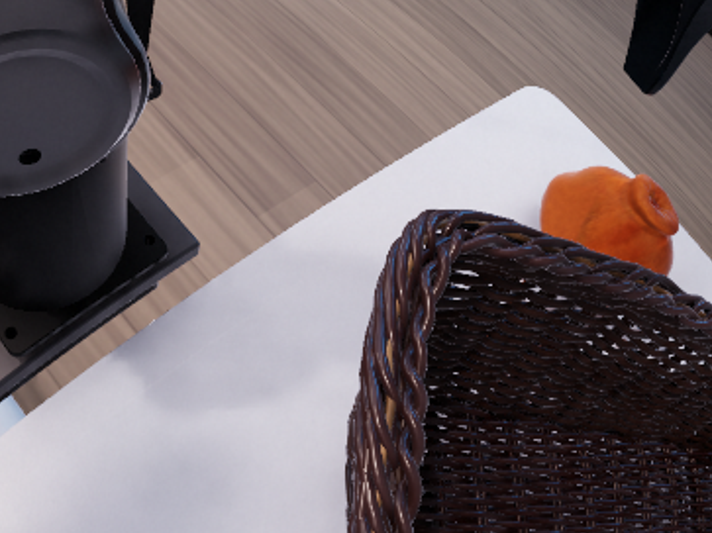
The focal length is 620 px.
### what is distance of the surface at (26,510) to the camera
21.0 centimetres.

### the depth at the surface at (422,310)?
16.3 centimetres.

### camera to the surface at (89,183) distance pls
17.8 centimetres.

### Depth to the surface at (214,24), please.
146.7 centimetres.

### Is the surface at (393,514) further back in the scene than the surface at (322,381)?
No.

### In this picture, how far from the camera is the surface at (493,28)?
182.0 centimetres.

